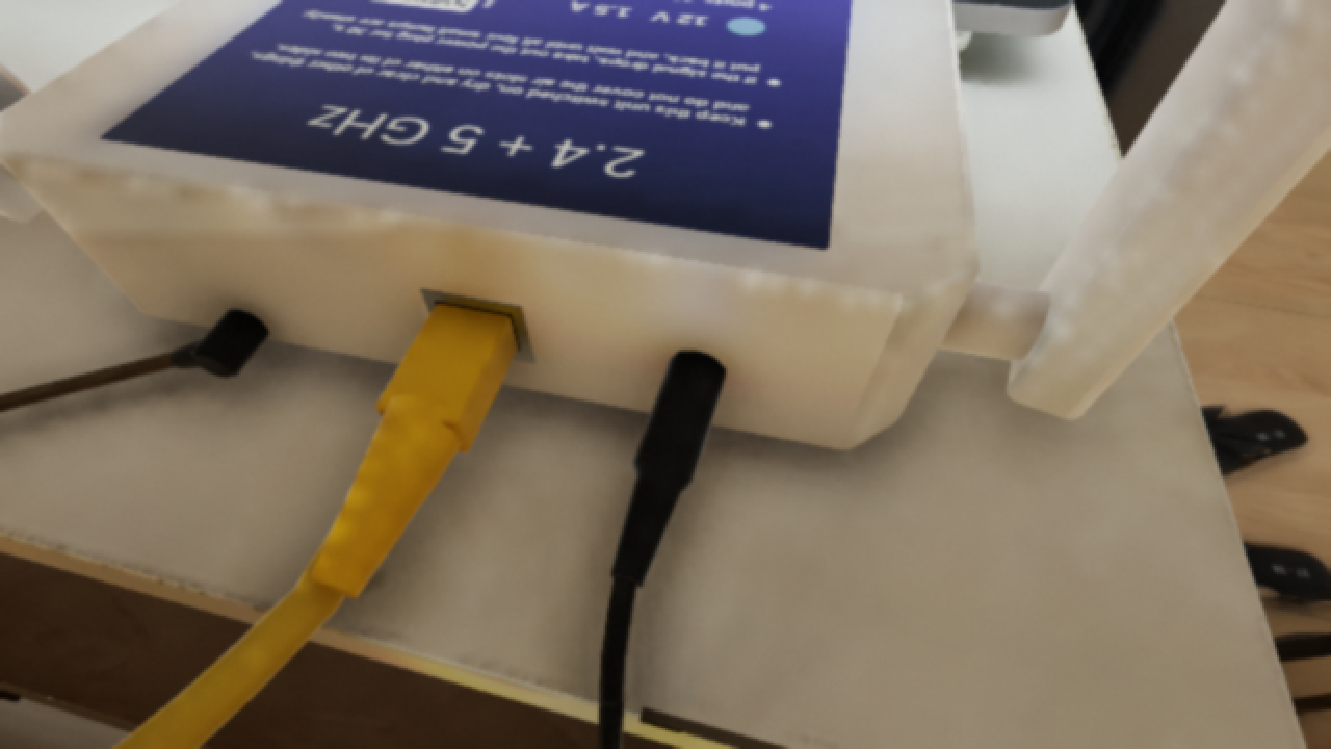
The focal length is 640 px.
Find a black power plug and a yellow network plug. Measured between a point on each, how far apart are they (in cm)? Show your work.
Black power plug: at (691, 408), depth ≈ 8.9 cm
Yellow network plug: at (456, 356), depth ≈ 9.1 cm
Difference across the image ≈ 3.4 cm
Depth difference = 9.1 - 8.9 = 0.2 cm
Distance = √(difference across the image² + depth difference²) = √(3.4² + 0.2²) = 3.4 cm
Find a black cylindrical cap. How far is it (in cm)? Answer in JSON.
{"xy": [231, 331], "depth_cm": 11.0}
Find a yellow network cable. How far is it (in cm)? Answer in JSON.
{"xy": [277, 650], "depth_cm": 7.2}
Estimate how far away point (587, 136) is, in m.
0.098
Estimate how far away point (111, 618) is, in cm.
84.5
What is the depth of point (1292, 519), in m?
0.953
